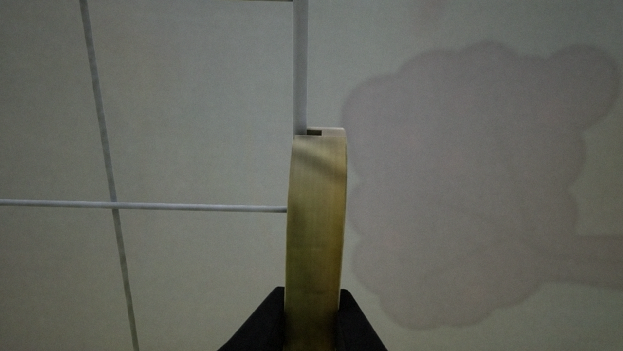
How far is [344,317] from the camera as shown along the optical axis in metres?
0.091

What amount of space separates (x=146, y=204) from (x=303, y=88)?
0.051 metres

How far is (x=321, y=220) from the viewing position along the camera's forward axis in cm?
8.8

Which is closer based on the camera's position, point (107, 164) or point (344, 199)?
point (344, 199)

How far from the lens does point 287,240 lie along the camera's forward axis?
0.089 meters

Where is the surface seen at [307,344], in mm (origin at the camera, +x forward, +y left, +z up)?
(98, 1, -38)

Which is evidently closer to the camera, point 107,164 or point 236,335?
point 236,335

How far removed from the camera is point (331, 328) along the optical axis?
0.317ft

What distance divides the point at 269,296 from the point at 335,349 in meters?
0.019

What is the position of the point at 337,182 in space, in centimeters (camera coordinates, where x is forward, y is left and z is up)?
(8.9, -0.5, -0.1)

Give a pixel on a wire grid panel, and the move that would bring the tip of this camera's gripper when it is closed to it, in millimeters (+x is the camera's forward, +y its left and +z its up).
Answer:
[90, 204], offset (0, 57, 26)

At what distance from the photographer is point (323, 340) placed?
0.320 ft

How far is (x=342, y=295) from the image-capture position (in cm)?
10.4

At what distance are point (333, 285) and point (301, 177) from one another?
0.024 meters

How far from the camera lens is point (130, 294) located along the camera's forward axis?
126mm

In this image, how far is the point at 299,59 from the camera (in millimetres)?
98
